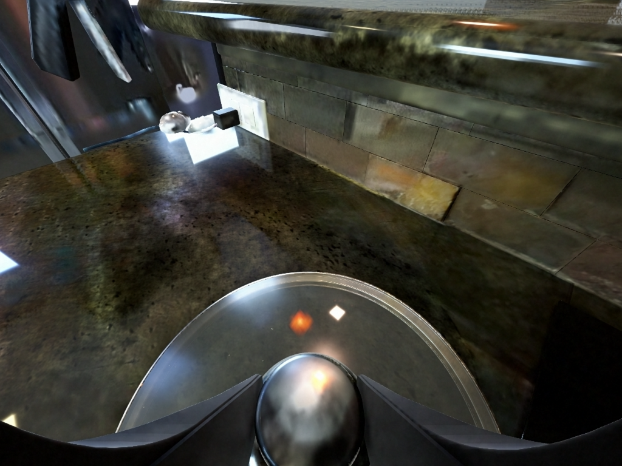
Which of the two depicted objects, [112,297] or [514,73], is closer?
[514,73]

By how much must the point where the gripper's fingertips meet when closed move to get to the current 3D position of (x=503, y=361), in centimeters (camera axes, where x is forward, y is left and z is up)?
(5.8, -13.3, -2.1)

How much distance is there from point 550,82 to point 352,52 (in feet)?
0.394

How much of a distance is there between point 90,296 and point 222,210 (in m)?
0.136

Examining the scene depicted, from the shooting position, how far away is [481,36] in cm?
13.2

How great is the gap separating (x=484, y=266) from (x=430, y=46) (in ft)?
0.603

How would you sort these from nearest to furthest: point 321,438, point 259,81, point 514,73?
point 321,438, point 514,73, point 259,81

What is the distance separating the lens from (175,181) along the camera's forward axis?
321 millimetres

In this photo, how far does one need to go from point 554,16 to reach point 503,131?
6.6 cm

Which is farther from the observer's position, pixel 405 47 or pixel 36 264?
pixel 36 264

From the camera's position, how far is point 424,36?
0.485ft

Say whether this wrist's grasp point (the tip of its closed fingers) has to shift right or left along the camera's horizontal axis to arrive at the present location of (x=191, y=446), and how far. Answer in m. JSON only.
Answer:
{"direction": "left", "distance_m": 0.022}

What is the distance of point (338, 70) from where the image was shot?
0.818 ft

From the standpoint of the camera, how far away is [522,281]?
0.215 m

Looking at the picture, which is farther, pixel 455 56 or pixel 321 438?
pixel 455 56

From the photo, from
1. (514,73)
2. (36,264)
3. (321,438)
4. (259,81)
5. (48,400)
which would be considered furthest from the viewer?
(259,81)

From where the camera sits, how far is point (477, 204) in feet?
0.768

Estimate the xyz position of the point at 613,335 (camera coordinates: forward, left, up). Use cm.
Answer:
(17.8, -21.7, -7.4)

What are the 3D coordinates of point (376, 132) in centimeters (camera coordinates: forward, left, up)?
(26.5, -7.0, 10.7)

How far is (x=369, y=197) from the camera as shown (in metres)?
0.298

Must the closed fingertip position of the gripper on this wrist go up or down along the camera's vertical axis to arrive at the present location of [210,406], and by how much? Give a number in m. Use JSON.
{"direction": "up", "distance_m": 0.022}

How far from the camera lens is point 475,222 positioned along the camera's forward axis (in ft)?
0.801

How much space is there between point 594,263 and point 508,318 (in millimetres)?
83

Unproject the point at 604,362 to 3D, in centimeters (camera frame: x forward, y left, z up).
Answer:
(16.5, -19.6, -8.6)

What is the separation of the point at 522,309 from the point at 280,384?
204mm

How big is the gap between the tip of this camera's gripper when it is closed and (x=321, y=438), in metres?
0.025

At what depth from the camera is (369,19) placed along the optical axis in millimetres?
166
